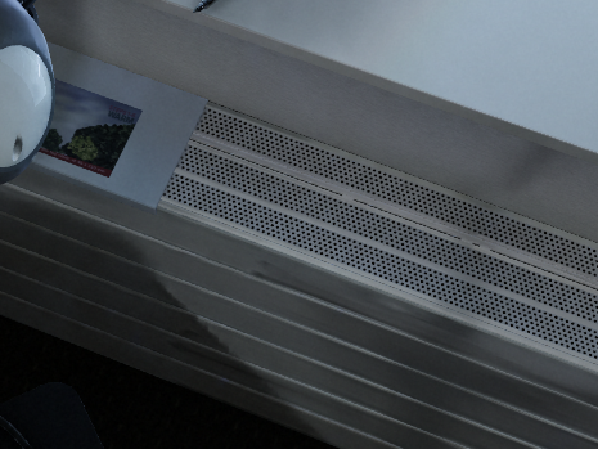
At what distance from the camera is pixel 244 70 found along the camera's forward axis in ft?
5.553

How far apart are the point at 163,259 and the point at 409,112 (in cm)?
30.6

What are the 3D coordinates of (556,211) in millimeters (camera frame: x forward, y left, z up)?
(1699, -226, 12)

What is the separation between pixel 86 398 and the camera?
89.64 inches

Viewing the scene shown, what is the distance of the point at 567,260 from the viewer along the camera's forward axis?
67.13 inches

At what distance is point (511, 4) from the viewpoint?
1620 mm

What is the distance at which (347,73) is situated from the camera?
5.260 ft

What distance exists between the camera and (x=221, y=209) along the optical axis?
67.60 inches

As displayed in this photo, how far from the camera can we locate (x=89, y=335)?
6.829ft

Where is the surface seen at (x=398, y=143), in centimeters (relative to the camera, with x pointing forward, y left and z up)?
(170.2, -8.8, 7.2)

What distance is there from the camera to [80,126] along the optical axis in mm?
1748

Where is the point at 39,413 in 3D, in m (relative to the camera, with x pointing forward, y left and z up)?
(1.495, 0.203, -0.148)

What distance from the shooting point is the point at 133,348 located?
206.3 centimetres

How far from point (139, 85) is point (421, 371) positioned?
37.5 cm
